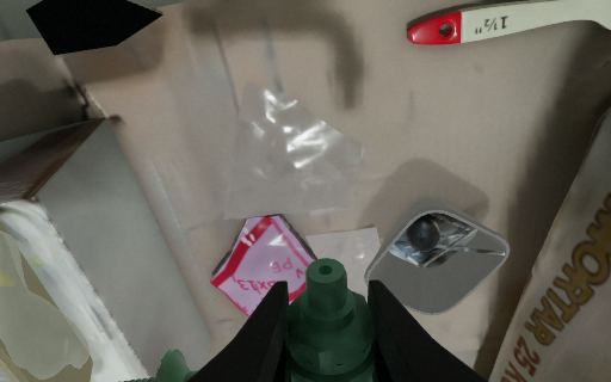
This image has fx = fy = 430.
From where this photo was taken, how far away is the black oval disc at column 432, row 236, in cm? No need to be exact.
33 cm
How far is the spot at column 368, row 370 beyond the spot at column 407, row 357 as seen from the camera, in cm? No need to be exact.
3 cm
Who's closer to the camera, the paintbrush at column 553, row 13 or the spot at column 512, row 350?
the paintbrush at column 553, row 13
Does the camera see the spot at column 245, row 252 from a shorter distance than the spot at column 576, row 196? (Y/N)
N
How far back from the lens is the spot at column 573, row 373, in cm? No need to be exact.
30 cm
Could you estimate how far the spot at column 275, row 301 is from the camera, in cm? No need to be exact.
10 cm
